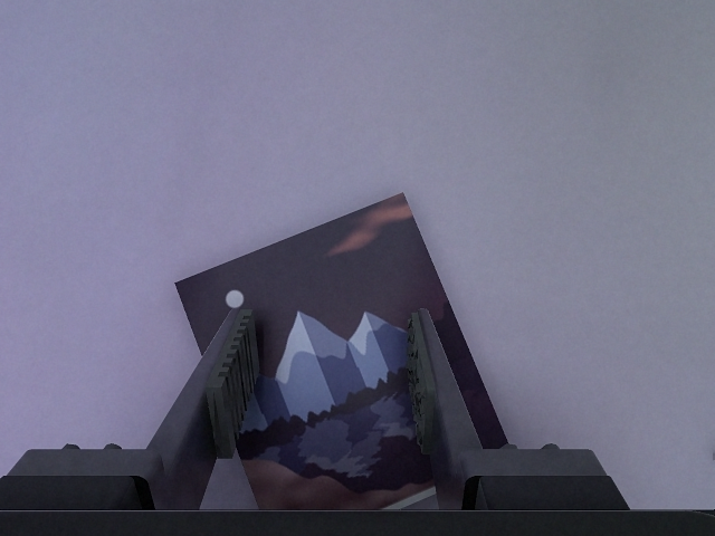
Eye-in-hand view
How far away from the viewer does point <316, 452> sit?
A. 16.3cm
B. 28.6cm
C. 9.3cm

A.

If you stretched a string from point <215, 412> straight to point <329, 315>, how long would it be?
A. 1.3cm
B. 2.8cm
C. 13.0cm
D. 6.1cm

D.

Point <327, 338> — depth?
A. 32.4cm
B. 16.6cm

B.

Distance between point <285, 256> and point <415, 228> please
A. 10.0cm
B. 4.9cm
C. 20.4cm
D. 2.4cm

B.

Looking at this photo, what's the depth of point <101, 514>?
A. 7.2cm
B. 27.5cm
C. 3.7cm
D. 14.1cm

A.

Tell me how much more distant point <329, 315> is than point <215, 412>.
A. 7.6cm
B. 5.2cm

B.

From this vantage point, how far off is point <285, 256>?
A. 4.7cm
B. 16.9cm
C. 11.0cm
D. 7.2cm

B.

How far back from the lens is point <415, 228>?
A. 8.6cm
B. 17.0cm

B.

